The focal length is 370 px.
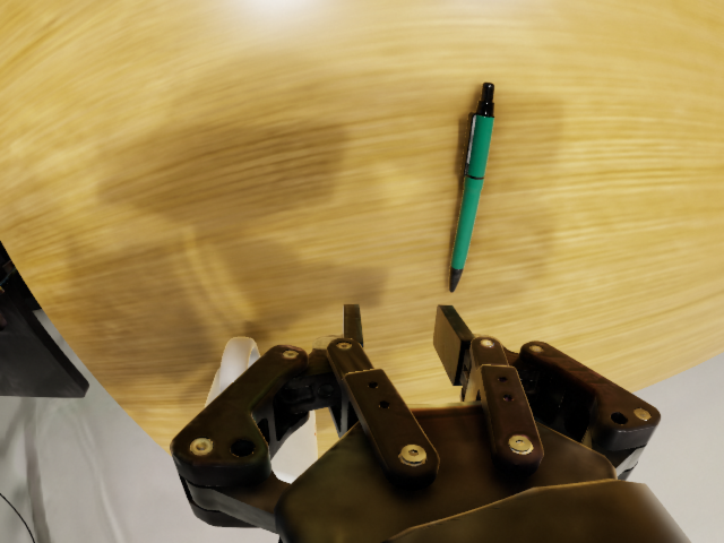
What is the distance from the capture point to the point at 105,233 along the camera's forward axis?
0.211m

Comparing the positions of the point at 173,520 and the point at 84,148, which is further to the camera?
the point at 173,520

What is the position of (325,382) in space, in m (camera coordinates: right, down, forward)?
(-0.012, 0.037, 0.118)

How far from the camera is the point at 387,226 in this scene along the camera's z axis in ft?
0.739

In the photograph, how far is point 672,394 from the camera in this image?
491 mm

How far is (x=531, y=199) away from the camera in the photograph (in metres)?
0.219

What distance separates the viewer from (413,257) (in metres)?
0.240

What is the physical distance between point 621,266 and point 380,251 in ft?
0.677

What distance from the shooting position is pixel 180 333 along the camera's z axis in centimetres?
26.7

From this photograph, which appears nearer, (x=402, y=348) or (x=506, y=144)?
(x=506, y=144)

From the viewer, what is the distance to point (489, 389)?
3.69 inches

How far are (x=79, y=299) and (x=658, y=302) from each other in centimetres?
53.1

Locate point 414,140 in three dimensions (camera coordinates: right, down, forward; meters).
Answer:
(0.029, -0.072, 0.194)

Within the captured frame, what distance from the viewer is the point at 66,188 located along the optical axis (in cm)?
18.8

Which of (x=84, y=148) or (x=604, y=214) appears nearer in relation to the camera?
(x=84, y=148)

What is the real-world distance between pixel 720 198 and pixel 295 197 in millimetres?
367

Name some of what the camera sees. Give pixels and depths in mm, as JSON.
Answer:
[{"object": "green pen", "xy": [472, 157], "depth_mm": 192}]

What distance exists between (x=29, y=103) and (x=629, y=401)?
33.3 cm
